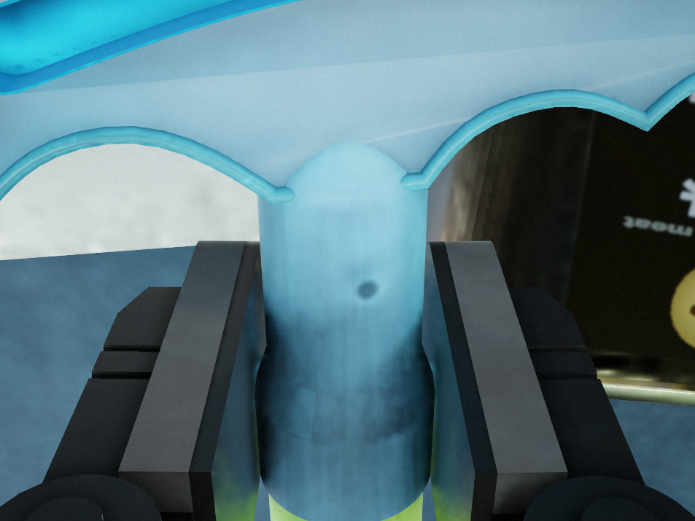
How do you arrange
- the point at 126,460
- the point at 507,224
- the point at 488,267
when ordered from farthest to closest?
the point at 507,224 > the point at 488,267 > the point at 126,460

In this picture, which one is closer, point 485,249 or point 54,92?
point 54,92

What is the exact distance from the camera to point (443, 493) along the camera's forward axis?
0.263ft

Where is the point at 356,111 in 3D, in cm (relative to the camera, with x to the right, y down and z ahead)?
(0.1, -1.2, 6.9)

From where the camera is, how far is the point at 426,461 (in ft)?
0.290

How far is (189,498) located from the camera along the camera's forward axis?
0.207 feet

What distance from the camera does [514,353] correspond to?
74mm

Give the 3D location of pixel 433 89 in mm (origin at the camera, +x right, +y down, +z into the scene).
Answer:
(7, -14, 69)

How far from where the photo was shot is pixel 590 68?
6.9 cm

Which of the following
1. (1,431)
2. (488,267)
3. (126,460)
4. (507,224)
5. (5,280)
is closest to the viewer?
(126,460)

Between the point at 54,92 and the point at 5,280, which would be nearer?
the point at 54,92

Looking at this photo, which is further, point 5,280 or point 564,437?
point 5,280

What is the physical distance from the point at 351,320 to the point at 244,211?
0.059m

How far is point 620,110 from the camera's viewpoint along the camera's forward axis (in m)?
0.070

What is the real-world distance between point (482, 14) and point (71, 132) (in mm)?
33

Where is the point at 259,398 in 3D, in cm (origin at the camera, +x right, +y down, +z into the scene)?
(-0.9, 1.3, 8.5)

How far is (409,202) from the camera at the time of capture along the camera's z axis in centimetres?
7.3

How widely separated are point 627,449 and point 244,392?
3.3cm

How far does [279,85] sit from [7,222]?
0.265 feet

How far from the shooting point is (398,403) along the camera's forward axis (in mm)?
82

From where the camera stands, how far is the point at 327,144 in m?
0.070
